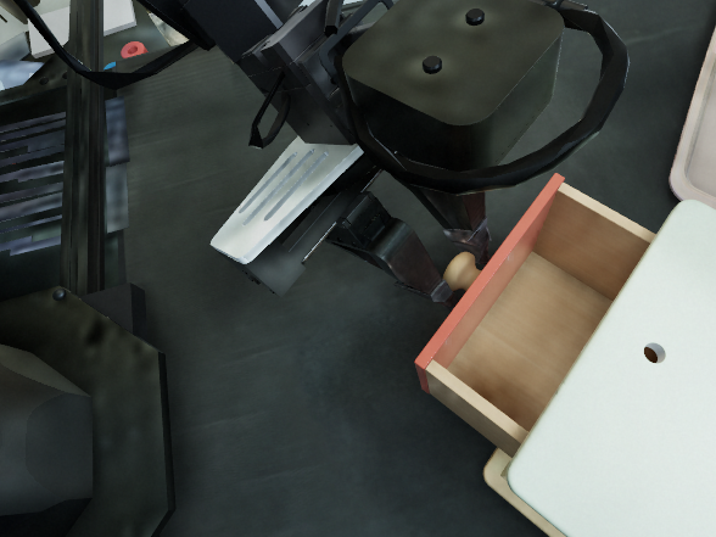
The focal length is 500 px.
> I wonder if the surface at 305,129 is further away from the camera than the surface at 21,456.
No
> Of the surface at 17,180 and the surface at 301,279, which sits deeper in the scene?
surface at 17,180
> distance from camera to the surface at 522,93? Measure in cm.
12.2
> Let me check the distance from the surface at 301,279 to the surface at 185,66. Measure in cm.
22.9
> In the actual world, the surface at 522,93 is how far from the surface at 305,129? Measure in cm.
10.9
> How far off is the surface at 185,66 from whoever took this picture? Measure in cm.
43.2
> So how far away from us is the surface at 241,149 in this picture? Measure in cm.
39.2
